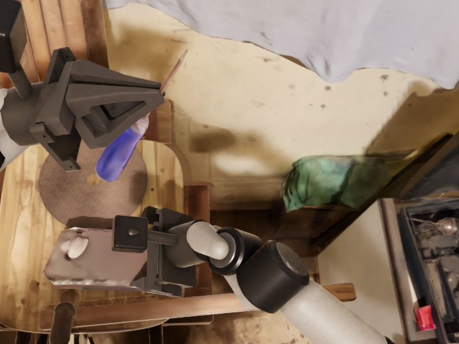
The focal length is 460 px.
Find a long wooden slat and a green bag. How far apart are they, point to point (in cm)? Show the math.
Long wooden slat: at (206, 303), depth: about 68.2 cm
Green bag: at (306, 186), depth: about 145.3 cm
Offset across the image: about 38.5 cm
Depth offset = 145.3 - 68.2 = 77.1 cm
Total distance = sqrt(offset across the image^2 + depth offset^2) = sqrt(38.5^2 + 77.1^2) = 86.2 cm
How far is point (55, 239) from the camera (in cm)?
72.2
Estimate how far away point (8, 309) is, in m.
0.68
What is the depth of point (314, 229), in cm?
174.1
